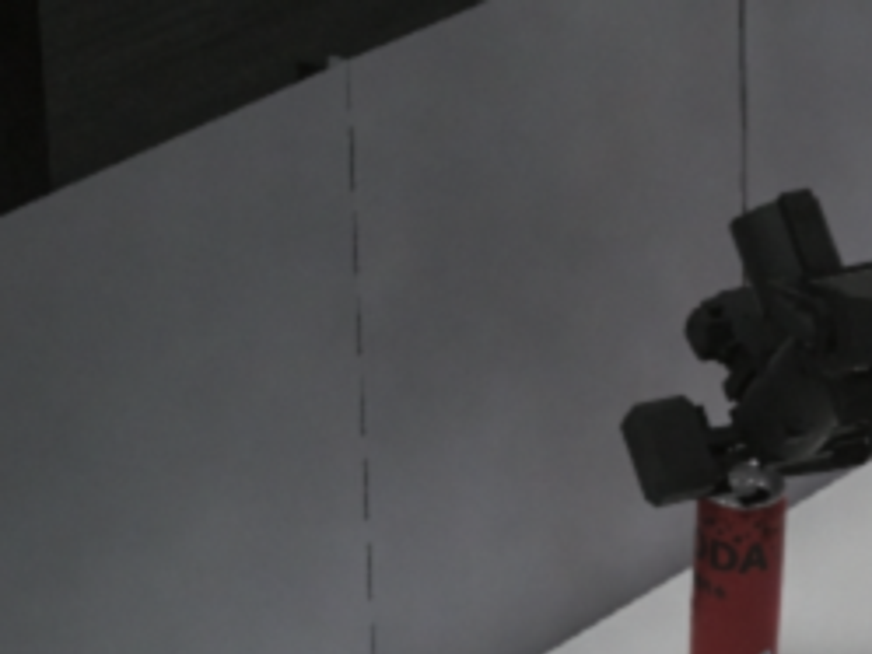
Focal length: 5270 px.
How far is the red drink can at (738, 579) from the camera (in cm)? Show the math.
Physical span ≈ 5.7 cm
Opposite edges: (694, 578), (784, 582)
Span in the image = √((784 - 694)² + (582 - 578)²) = 90 px
Distance = focal length × physical span / span in the image = 5270 × 5.7 / 90 = 333.8 cm
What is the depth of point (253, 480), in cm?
313.5
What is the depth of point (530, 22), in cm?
327.2
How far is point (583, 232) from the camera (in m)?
3.37
